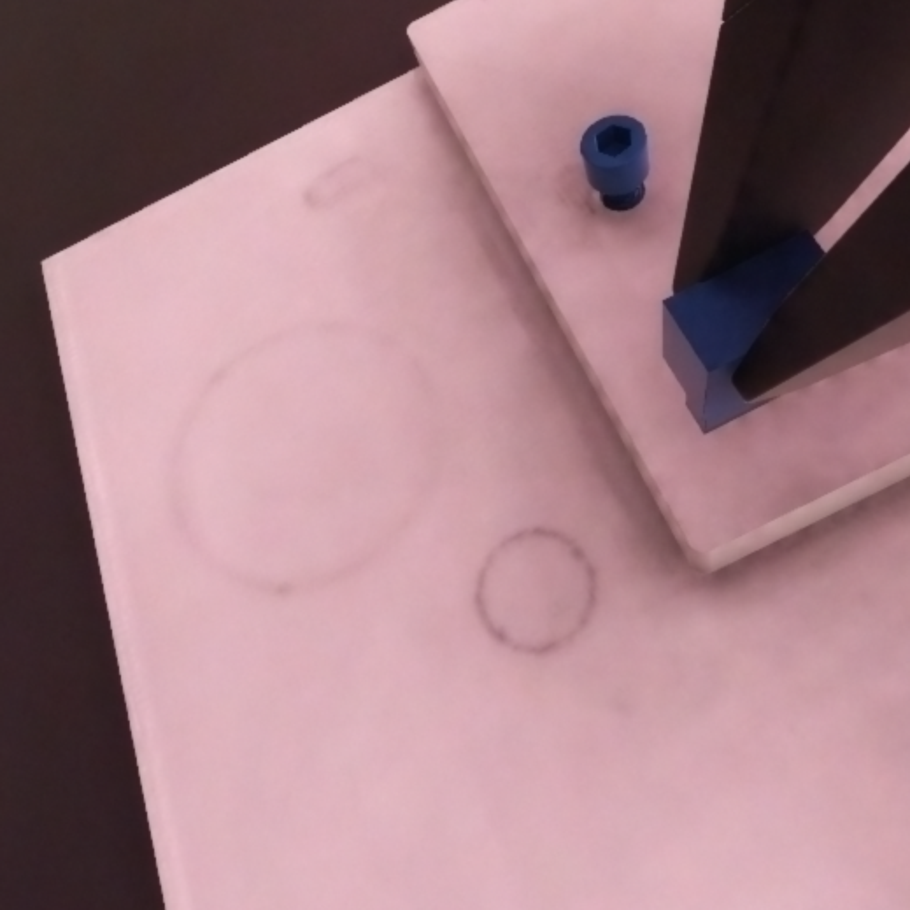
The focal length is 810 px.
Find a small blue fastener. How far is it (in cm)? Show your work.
Location: (607, 148)
Edge pixels: (611, 115), (621, 210)
Size in pixels = sqrt((621 - 611)**2 + (210 - 115)**2) = 96 px
True size ~ 1.8 cm
Depth = focal length * true size / size in pixels = 810 * 1.8 / 96 = 15.2 cm
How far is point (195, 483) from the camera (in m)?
0.18
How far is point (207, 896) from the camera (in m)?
0.14
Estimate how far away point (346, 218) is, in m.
0.20
